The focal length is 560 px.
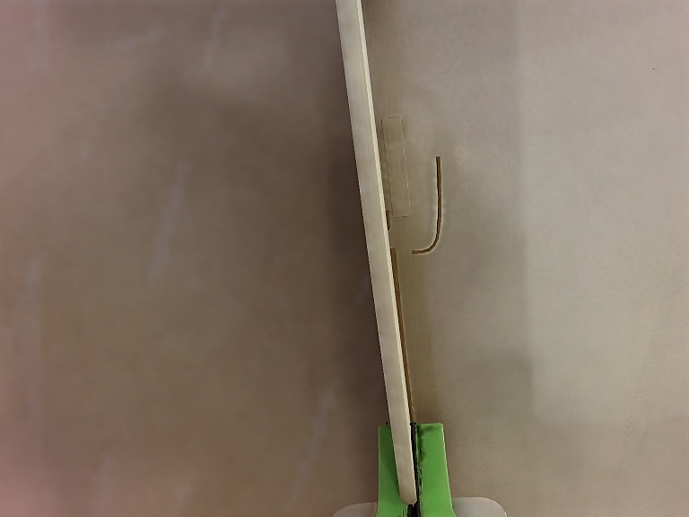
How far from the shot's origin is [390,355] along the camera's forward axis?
0.371 feet

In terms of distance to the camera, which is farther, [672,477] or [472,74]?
[672,477]

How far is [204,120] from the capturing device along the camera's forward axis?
0.577 feet

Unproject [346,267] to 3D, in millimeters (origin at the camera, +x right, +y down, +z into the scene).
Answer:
(1, 3, 203)

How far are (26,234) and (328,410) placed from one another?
0.121m

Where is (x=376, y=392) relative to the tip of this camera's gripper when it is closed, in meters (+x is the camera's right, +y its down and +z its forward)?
(-0.006, -0.003, 0.063)

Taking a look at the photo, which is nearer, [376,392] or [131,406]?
[131,406]

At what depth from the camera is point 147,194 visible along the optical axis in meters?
0.176

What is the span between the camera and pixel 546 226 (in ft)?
0.484

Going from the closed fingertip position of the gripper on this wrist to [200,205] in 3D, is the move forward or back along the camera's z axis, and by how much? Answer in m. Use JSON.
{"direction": "forward", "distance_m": 0.025}

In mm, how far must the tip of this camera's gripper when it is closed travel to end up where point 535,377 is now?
43

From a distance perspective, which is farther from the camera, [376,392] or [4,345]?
[376,392]

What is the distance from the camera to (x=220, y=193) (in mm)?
183

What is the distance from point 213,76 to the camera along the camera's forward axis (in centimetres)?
17.3

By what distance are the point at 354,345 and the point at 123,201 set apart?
0.316ft

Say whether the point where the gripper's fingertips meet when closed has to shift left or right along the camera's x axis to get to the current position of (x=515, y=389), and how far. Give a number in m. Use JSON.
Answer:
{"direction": "right", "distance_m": 0.031}

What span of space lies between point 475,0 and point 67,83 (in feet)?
0.379

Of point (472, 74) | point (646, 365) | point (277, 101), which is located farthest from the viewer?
point (277, 101)

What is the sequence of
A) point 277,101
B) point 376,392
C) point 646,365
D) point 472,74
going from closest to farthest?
1. point 472,74
2. point 646,365
3. point 277,101
4. point 376,392

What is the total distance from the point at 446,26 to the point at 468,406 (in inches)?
4.12

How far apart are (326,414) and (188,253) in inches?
3.23

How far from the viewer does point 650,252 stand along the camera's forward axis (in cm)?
14.8

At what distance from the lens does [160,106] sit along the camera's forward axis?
0.560 feet

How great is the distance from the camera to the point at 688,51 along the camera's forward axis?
133 millimetres

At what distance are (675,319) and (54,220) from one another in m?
0.182

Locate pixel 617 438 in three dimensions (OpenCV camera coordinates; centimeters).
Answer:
(8.1, 5.3, 16.5)

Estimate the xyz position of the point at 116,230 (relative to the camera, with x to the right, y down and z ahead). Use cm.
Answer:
(-7.2, -0.9, 17.6)
